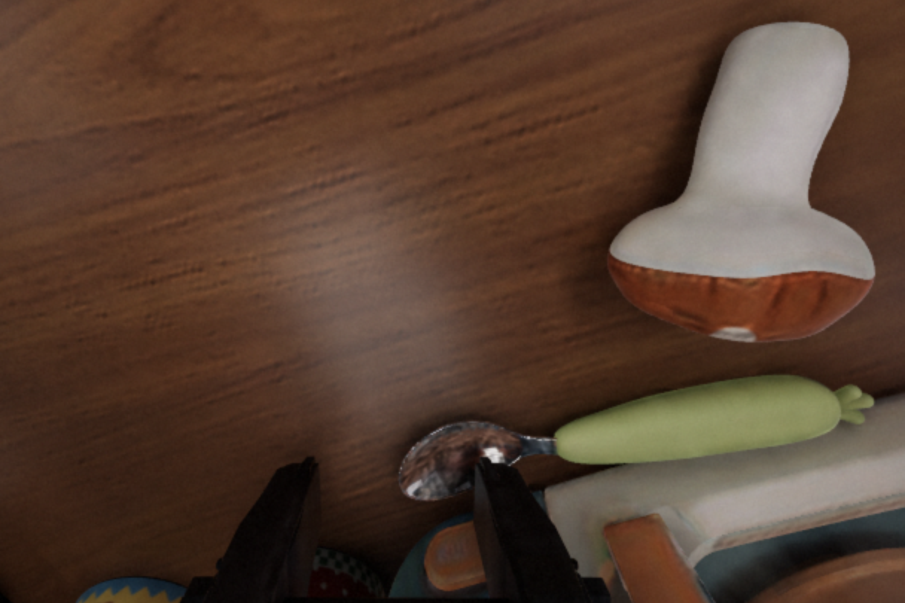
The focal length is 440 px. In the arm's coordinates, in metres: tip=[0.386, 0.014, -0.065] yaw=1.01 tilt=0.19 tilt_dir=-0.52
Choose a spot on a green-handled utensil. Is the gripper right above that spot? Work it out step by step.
Green-handled utensil: pixel (436, 456)
Spot straight below the gripper: (397, 440)
Offset right in the picture ≈ 0.013 m
Offset up in the picture ≈ 0.001 m
Picture right, in the arm's axes = (cos(yaw), sin(yaw)) = (cos(1.01), sin(1.01)) = (0.532, 0.847)
Picture up, in the arm's axes = (-sin(yaw), cos(yaw)) = (-0.847, 0.532)
Move = offset right · picture right + offset up · picture up = 0.013 · (0.532, 0.847) + 0.001 · (-0.847, 0.532) = (0.006, 0.012) m
Target = tip + move = (0.386, 0.014) + (0.006, 0.012) = (0.392, 0.026) m
Distance to move = √(0.006² + 0.012²) = 0.013 m
Lined up (within 0.02 m)? 0.013 < 0.02, so yes
